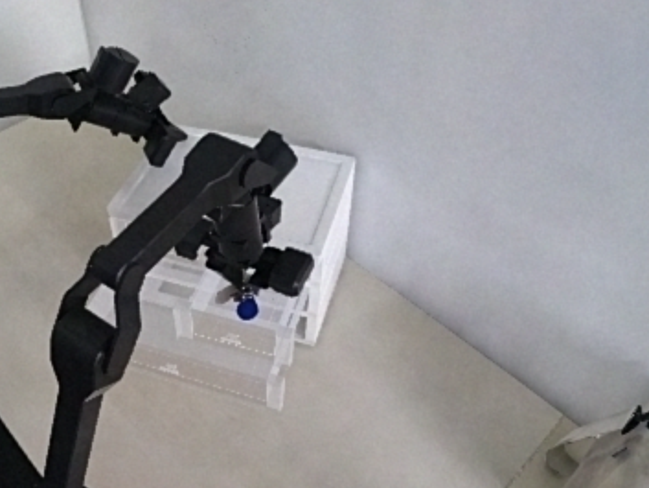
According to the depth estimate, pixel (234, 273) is 91 centimeters from the camera.
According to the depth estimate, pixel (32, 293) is 117 centimeters from the camera.
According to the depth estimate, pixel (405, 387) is 109 centimeters from the camera.
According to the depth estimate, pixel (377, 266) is 125 centimeters from the camera.
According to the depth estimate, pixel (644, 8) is 67 centimeters from the camera.
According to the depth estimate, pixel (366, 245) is 124 centimeters from the camera.
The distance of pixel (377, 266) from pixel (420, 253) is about 12 centimeters.
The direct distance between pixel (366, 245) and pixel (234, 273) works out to 39 centimeters.
